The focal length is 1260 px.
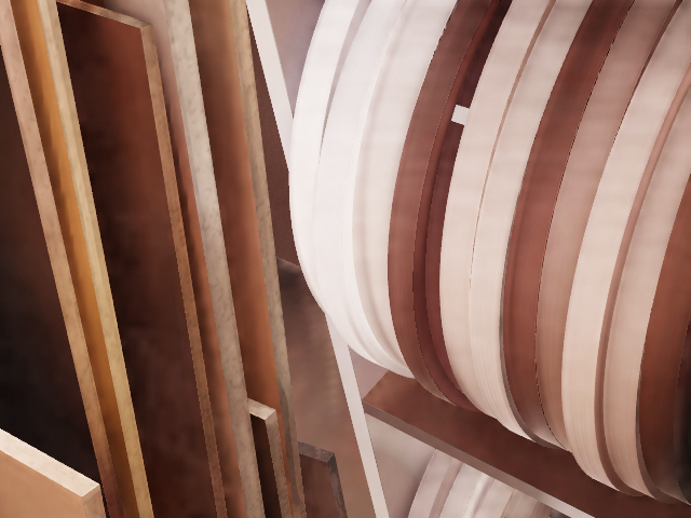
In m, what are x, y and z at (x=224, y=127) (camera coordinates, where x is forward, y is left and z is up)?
(1.104, 0.106, 0.115)

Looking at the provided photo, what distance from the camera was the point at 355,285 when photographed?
0.86m

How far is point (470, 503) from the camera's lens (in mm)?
1150

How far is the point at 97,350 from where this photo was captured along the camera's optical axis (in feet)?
3.63

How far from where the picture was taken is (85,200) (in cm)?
101.8

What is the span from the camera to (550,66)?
70.5 centimetres

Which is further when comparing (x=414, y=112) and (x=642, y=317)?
(x=414, y=112)

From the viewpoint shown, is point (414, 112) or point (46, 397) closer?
point (414, 112)

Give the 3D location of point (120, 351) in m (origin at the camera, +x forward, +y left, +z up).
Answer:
(1.110, 0.198, -0.081)

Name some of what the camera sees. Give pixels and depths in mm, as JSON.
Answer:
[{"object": "white roll", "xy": [334, 33], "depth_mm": 797}, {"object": "red brown roll", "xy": [446, 75], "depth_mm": 748}]

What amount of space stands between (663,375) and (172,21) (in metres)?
0.48

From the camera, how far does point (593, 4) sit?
2.304ft

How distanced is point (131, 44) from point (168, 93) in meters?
0.05

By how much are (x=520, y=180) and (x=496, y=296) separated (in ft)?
0.24

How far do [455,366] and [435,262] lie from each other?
75 millimetres

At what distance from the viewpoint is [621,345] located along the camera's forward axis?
70.4 cm

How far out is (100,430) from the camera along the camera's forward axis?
1.15m

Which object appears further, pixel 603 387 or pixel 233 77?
pixel 233 77
